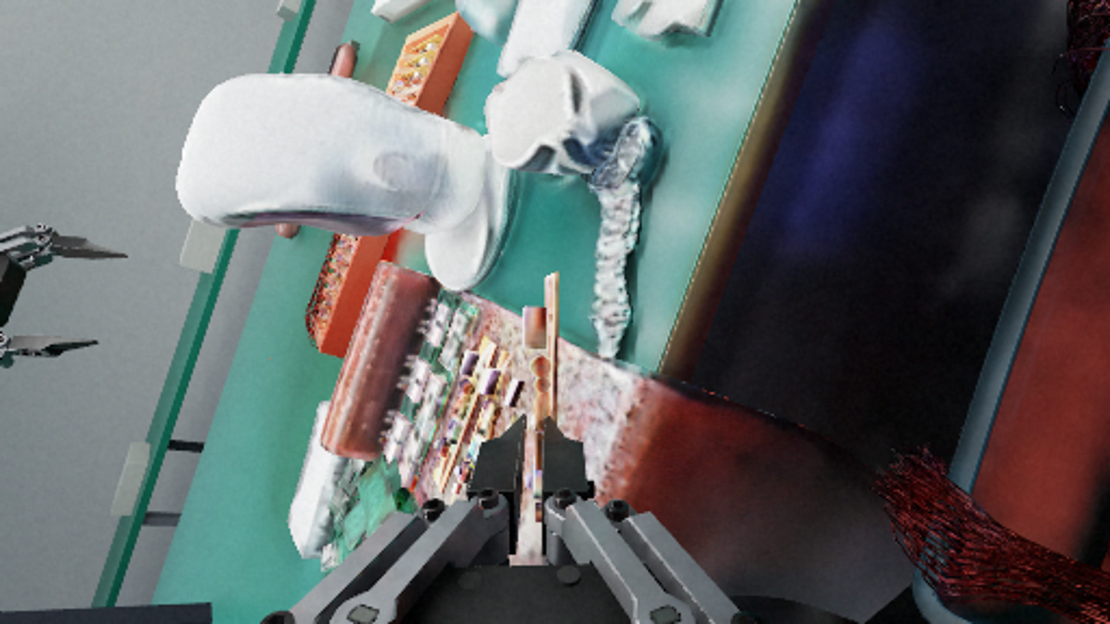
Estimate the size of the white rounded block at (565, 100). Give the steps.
True size ~ 7.3 cm
Edge pixels: (519, 170), (592, 60)
Size in the image = sqrt((592 - 519)**2 + (170 - 60)**2) = 132 px
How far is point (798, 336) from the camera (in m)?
1.03
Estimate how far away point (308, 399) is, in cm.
69.1
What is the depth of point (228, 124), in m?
0.30
